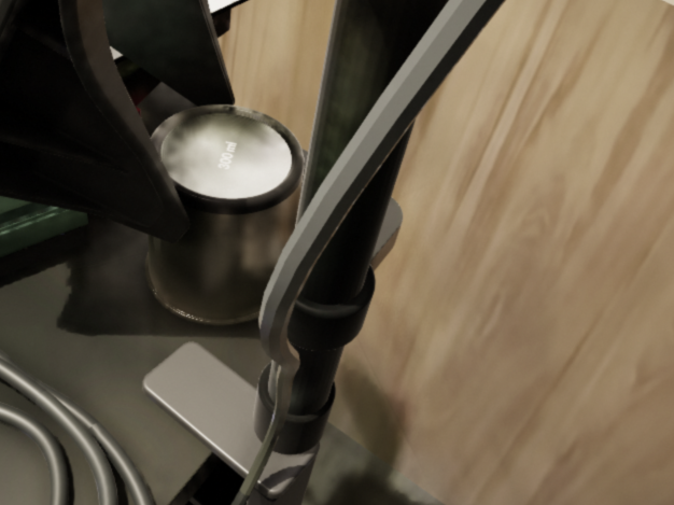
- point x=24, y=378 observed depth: 0.261 metres
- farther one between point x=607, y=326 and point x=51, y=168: point x=607, y=326
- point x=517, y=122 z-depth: 0.697 metres
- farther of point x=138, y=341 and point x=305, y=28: point x=305, y=28
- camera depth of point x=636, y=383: 0.804 metres
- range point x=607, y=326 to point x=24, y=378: 0.664 metres
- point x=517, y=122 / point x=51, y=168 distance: 0.548 metres
